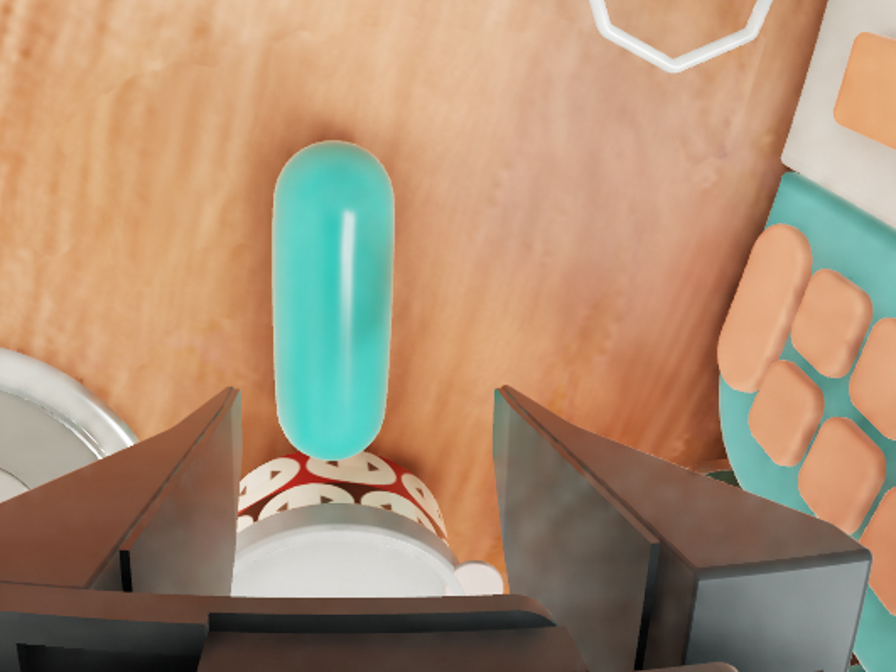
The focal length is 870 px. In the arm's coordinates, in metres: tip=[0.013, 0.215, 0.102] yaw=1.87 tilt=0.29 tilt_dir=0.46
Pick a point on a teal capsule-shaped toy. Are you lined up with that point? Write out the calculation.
Teal capsule-shaped toy: at (329, 417)
Where the gripper would land: (356, 343)
Gap right in the image ≈ -0.005 m
Gap up in the image ≈ -0.017 m
Image right, in the arm's axes = (cos(yaw), sin(yaw)) = (cos(1.87), sin(1.87)) = (-0.295, 0.956)
Image up, in the arm's axes = (-sin(yaw), cos(yaw)) = (-0.956, -0.295)
Move = gap right * image right + gap up * image up = -0.005 * (-0.295, 0.956) + (-0.017) * (-0.956, -0.295) = (0.018, 0.000) m
Goal = tip + move = (0.013, 0.215) + (0.018, 0.000) = (0.031, 0.215) m
Distance to move = sqrt(0.018^2 + 0.000^2) = 0.018 m
Lined up (within 0.02 m)? 0.018 < 0.02, so yes
